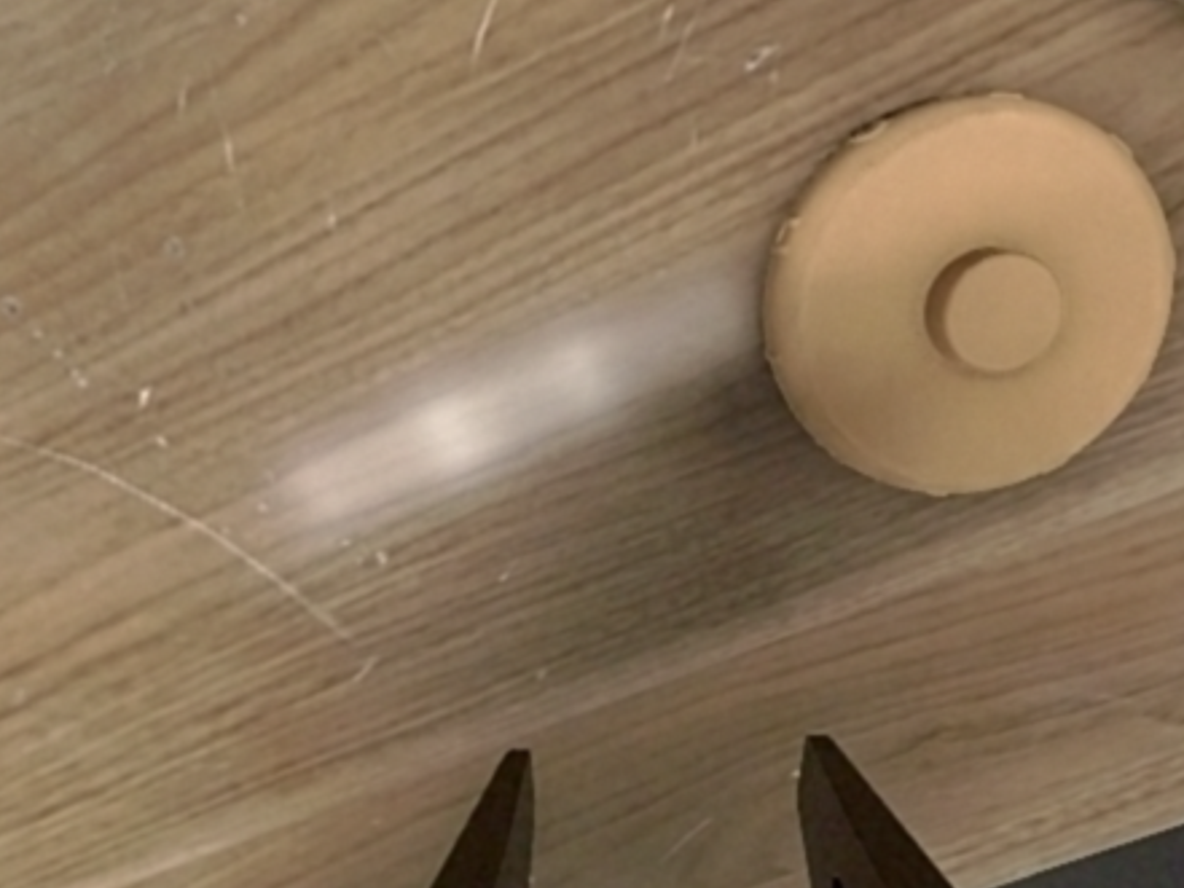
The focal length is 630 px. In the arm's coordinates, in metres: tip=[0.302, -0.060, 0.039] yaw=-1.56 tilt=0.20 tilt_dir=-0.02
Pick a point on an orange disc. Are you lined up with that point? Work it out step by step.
Orange disc: at (941, 376)
Spot straight below the gripper: (643, 520)
Error right in the picture ≈ 0.067 m
Error up in the picture ≈ 0.043 m
Picture right, in the arm's axes = (cos(yaw), sin(yaw)) = (cos(-1.56), sin(-1.56)) = (0.011, -1.000)
Picture up, in the arm's axes = (-sin(yaw), cos(yaw)) = (1.000, 0.011)
Move = error right × picture right + error up × picture up = 0.067 × (0.011, -1.000) + 0.043 × (1.000, 0.011) = (0.044, -0.067) m
Target = tip + move = (0.302, -0.060) + (0.044, -0.067) = (0.346, -0.127) m
Length of the move = √(0.044² + (-0.067)²) = 0.080 m
Lined up (within 0.02 m)? 0.080 ≥ 0.02, so no
